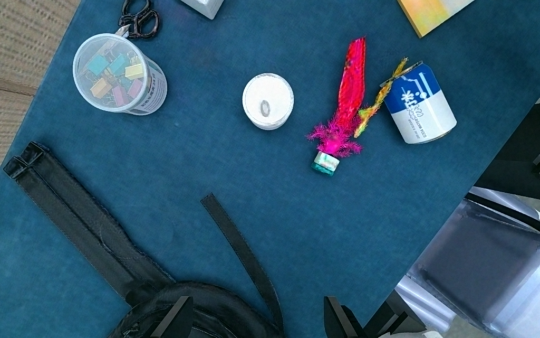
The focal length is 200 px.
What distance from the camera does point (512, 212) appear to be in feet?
1.353

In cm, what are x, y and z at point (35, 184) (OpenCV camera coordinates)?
(-40.1, 2.6, 34.7)

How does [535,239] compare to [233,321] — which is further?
[535,239]

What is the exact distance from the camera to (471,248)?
0.447m

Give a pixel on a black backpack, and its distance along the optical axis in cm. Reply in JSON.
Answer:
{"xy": [127, 274], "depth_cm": 36.5}

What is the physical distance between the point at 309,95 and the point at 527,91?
35.9 cm

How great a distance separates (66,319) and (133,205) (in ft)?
0.879

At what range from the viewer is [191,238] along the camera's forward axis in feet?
1.209

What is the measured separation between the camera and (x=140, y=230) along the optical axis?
367 mm

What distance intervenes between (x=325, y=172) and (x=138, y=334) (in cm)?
40.1

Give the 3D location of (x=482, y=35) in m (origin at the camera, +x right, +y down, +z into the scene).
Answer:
(0.342, -0.214, 0.326)

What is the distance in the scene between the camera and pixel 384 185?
1.165ft

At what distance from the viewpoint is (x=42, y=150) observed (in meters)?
0.337

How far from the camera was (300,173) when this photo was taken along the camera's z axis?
1.160 ft

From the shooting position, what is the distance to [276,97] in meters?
0.273

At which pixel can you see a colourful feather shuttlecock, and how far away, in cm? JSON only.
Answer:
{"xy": [356, 80], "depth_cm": 29.8}

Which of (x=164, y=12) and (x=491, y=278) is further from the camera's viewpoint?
(x=491, y=278)

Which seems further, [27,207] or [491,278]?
[491,278]

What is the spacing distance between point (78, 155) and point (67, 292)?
262 millimetres

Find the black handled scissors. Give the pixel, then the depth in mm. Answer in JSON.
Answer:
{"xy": [125, 34], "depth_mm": 325}
